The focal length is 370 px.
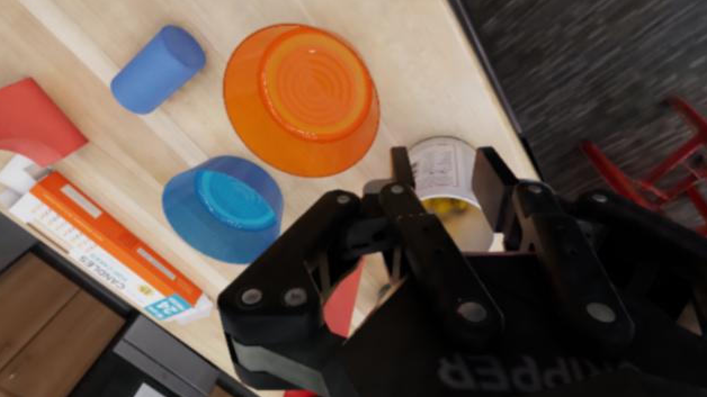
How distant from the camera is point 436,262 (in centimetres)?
8.5

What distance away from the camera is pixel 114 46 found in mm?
321

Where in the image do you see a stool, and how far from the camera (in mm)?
[632, 194], 1028 mm

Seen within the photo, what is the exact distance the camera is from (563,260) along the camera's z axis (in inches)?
3.36

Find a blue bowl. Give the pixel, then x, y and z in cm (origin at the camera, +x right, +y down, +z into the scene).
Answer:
[243,219], at (-12.4, 2.4, 41.7)

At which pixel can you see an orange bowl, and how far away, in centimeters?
[315,80], 30.4 centimeters

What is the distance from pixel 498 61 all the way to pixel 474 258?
1.284 metres

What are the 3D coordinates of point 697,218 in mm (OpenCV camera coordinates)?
(1313, 77, 1406)

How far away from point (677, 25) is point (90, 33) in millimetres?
1429

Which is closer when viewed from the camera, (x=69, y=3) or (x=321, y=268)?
(x=321, y=268)

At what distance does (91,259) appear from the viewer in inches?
18.52

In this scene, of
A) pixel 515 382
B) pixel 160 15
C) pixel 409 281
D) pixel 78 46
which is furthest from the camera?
pixel 78 46

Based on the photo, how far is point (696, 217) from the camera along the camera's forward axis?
4.605 feet

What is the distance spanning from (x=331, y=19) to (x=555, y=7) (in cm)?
111.1

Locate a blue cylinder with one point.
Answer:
(155,71)

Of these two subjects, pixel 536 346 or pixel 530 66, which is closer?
pixel 536 346

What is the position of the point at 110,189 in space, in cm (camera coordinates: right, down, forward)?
(-28.2, -1.0, 42.8)

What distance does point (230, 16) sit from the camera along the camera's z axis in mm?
289

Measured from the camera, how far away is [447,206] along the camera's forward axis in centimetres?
33.6

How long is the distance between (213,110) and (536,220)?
0.314m

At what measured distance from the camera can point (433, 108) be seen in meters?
0.306

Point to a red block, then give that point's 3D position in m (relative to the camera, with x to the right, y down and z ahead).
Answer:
(19, 119), at (-0.304, -0.072, 0.336)
